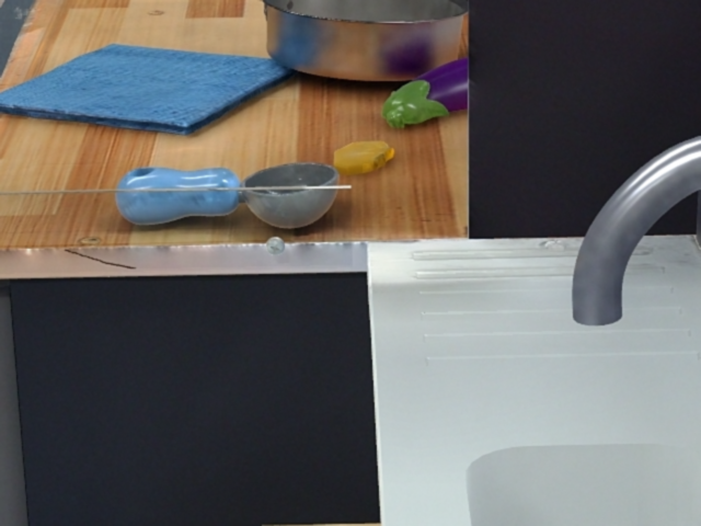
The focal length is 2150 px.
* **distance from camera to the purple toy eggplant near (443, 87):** 93.6cm
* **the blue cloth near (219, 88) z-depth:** 96.1cm
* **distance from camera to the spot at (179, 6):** 112.7cm
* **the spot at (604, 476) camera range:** 63.4cm
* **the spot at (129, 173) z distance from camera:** 81.0cm
